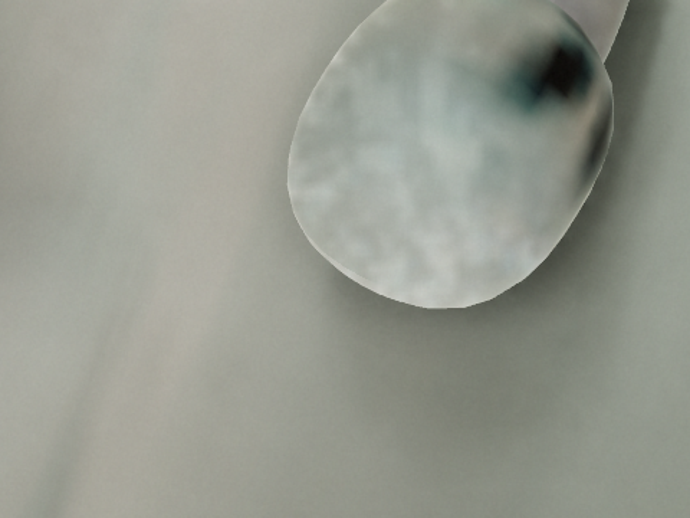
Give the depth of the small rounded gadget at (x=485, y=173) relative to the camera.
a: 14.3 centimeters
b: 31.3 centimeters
a

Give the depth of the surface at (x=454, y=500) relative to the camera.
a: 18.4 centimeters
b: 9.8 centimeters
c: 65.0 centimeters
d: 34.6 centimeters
a

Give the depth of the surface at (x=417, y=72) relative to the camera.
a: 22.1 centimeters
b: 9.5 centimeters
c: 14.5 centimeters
c

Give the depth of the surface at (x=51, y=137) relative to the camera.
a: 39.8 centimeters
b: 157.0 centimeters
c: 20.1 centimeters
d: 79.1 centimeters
c

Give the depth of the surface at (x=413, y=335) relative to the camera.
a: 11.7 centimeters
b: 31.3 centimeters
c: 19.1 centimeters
c

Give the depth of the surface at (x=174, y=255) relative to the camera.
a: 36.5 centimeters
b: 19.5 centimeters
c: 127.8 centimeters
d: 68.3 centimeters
b

